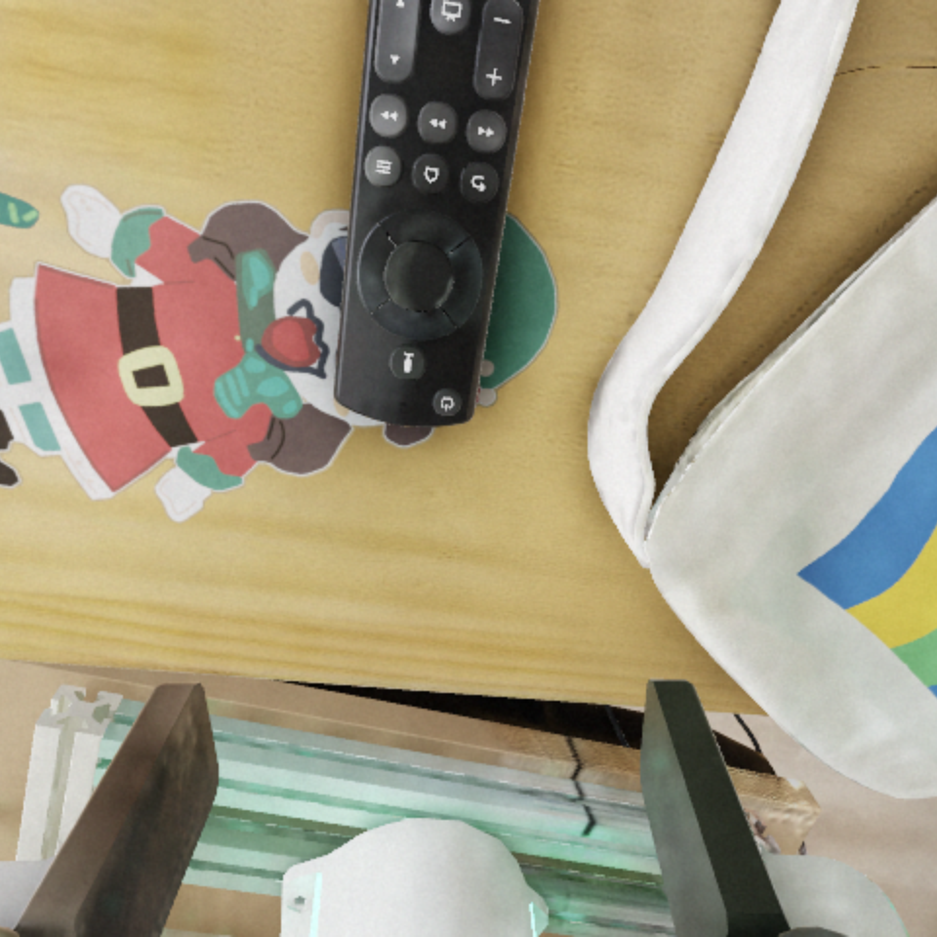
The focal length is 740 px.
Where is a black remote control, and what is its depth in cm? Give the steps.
Position in the image: (422, 139)
Edges: (351, 202), (505, 216)
Size in the image = sqrt((505 - 351)^2 + (216 - 202)^2) = 155 px
Physical size: about 3.6 cm
Distance from the camera = focal length * physical size / size in the image = 740 * 3.6 / 155 = 17.2 cm
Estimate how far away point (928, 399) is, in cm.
21.5
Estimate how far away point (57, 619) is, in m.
0.219
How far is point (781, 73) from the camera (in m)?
0.173
